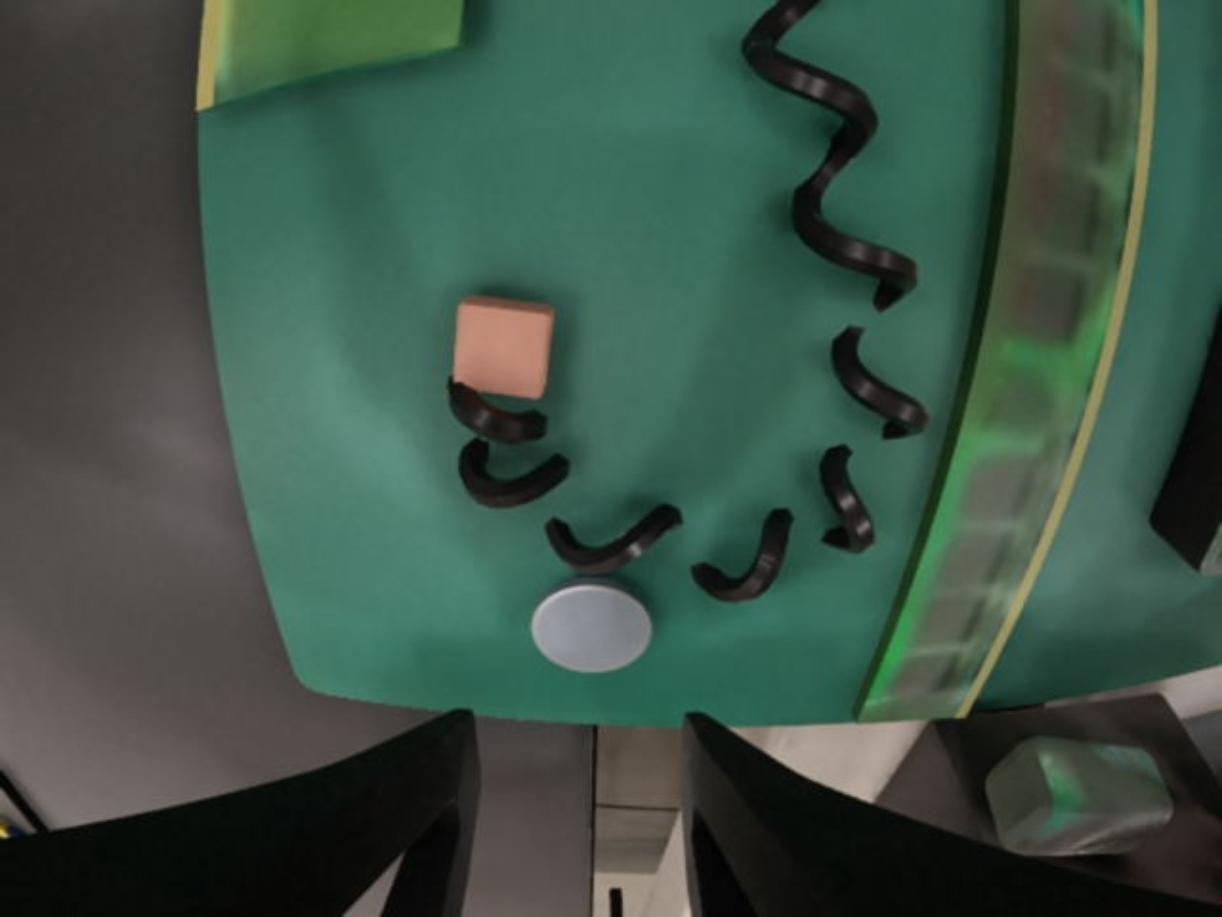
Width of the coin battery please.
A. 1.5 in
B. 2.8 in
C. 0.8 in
C
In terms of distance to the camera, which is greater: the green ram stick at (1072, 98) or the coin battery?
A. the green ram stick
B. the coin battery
B
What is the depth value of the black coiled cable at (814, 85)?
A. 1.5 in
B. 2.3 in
B
